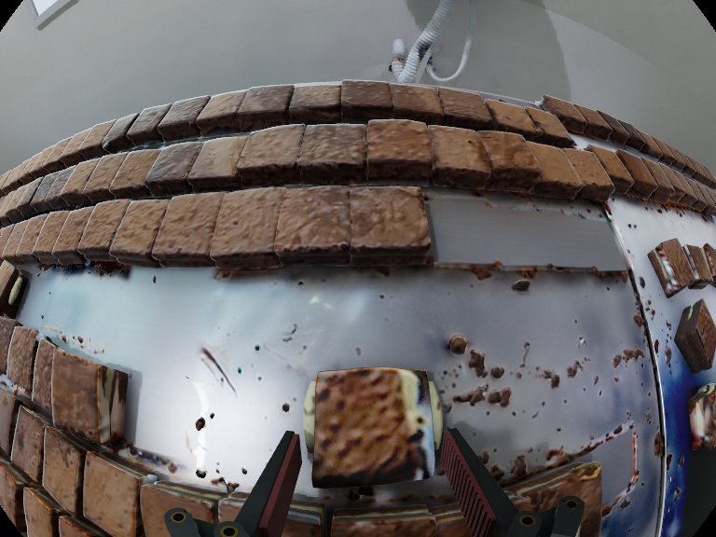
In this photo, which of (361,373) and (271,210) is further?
(271,210)

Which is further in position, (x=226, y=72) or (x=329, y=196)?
(x=226, y=72)

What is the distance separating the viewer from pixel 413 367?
18.3 centimetres

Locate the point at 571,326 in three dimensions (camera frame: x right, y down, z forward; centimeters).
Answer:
(17.3, 4.7, 19.4)

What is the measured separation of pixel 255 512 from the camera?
7.7 cm

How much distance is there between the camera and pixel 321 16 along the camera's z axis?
26.50 inches

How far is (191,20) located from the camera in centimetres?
61.1

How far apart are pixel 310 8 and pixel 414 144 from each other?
819 millimetres

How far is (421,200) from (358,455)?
0.583 ft

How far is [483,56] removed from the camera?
0.771 m

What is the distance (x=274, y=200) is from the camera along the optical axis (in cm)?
21.8

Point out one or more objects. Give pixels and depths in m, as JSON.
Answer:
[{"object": "brown chocolate square", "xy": [374, 447], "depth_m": 0.140}]

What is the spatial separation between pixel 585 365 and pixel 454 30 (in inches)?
39.41

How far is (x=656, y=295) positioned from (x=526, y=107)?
280 mm

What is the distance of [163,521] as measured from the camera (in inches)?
4.06

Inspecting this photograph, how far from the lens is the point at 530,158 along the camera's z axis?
0.239 metres

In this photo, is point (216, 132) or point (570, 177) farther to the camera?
point (216, 132)

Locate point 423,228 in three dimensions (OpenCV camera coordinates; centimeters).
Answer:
(4.6, -2.8, 20.4)
